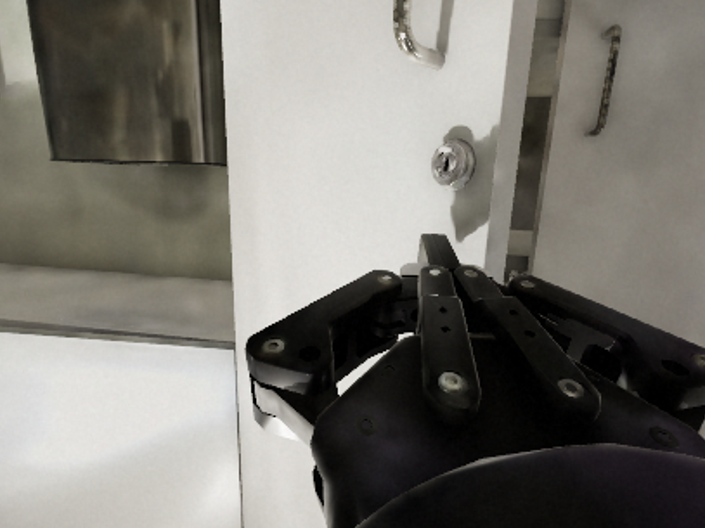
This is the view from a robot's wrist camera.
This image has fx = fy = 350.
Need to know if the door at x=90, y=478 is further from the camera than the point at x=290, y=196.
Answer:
Yep.
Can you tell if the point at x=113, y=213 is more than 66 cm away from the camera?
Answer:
Yep.
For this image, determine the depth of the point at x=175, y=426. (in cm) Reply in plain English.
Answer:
Its depth is about 56.7 cm.
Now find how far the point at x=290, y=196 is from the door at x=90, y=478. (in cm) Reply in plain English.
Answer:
roughly 63.2 cm
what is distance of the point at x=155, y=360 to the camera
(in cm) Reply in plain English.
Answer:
Depth: 54.4 cm.
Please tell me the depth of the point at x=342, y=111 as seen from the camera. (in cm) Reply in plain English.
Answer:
Its depth is about 24.2 cm.
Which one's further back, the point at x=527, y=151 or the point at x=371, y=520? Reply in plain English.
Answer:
It's the point at x=527, y=151.
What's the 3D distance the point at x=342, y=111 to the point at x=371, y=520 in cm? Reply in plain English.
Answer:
Looks like 23.9 cm.
